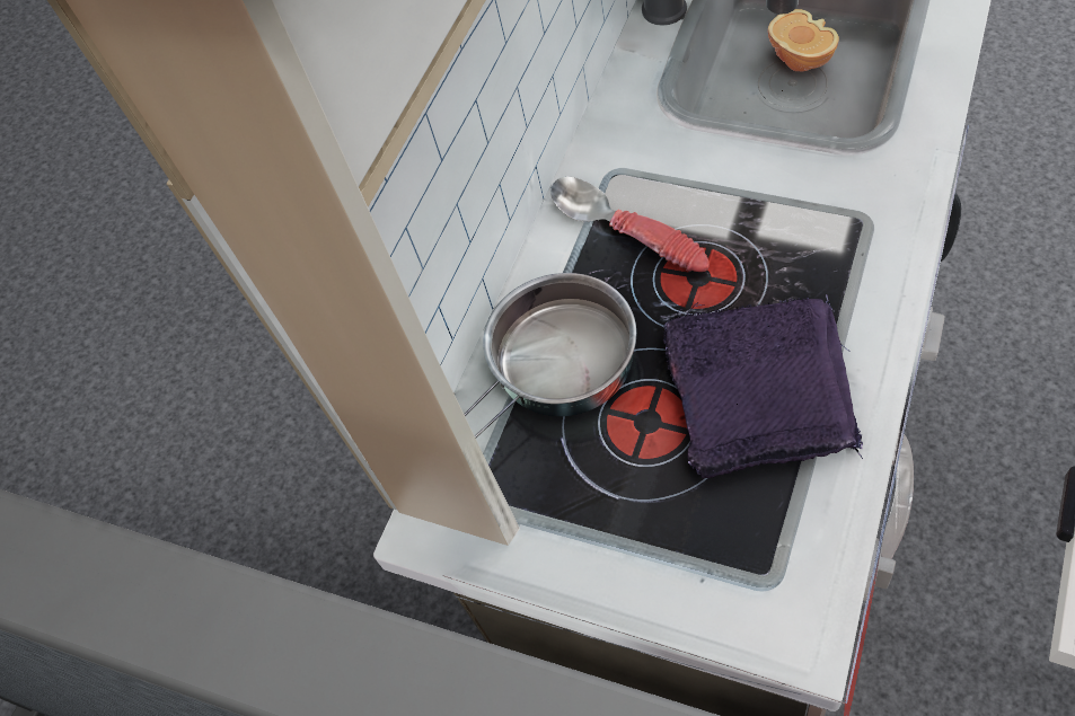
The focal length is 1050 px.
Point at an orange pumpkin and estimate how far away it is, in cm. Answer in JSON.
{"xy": [803, 37], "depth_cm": 87.6}
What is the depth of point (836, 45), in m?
0.868
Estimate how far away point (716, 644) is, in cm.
57.9
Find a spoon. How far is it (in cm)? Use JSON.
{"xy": [660, 240], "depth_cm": 70.9}
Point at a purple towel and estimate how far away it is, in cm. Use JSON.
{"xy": [740, 404], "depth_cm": 64.0}
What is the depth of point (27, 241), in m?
1.658
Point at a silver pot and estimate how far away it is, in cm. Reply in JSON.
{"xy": [538, 332], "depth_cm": 69.5}
